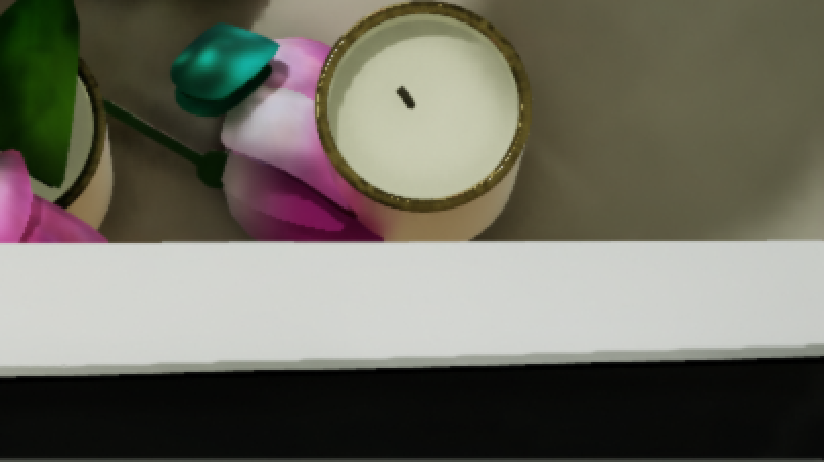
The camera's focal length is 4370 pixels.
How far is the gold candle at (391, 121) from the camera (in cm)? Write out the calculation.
Actual size ≈ 5.2 cm
Edges: (315, 121), (531, 121)
Size in pixels = 531 − 315 = 216 px
Distance from the camera = focal length × actual size / size in pixels = 4370 × 5.2 / 216 = 105.2 cm
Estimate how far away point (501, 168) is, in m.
1.042
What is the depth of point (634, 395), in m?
0.904
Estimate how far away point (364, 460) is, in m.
0.907
